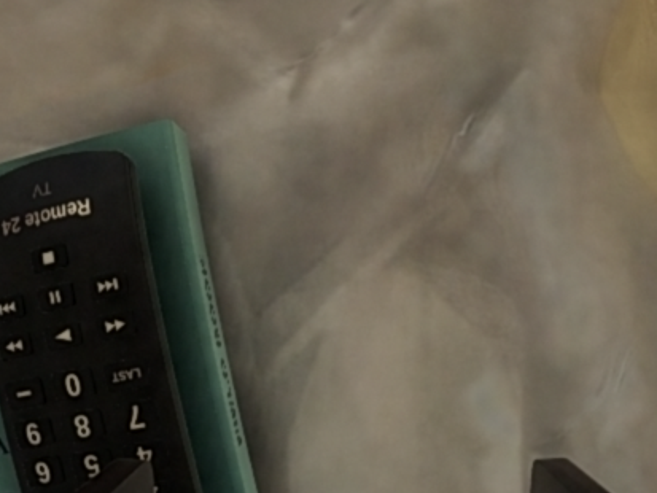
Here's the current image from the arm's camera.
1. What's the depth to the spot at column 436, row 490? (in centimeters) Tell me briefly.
Around 20.2 cm.
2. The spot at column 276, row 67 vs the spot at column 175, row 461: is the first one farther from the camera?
yes
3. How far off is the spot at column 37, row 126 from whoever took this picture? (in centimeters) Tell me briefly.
Roughly 20.9 cm.
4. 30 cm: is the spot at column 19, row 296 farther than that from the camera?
no
